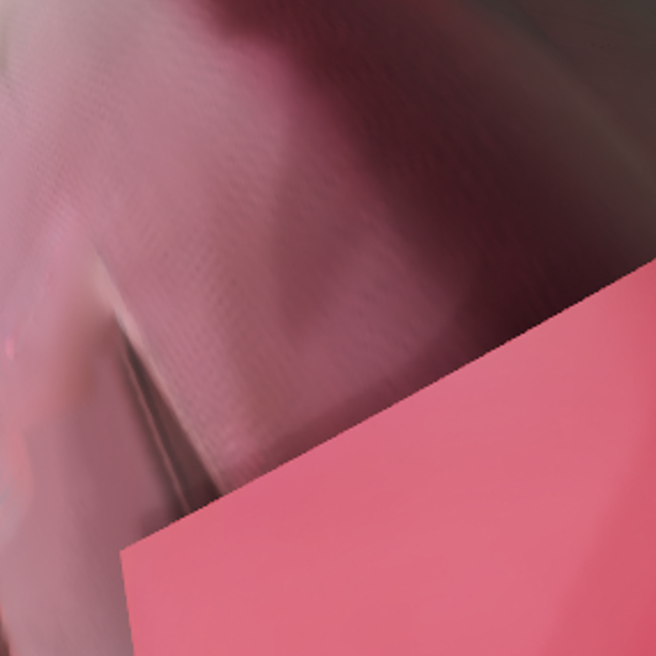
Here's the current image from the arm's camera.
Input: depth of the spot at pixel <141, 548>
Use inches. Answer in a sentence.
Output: The spot at pixel <141, 548> sits about 5.1 inches away.
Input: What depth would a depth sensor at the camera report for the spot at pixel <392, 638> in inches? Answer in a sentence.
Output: The camera is 3.1 inches from the spot at pixel <392, 638>.
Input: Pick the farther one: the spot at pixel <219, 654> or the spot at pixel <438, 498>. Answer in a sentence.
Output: My answer is the spot at pixel <219, 654>.
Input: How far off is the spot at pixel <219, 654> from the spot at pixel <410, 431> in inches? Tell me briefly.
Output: 2.0 inches
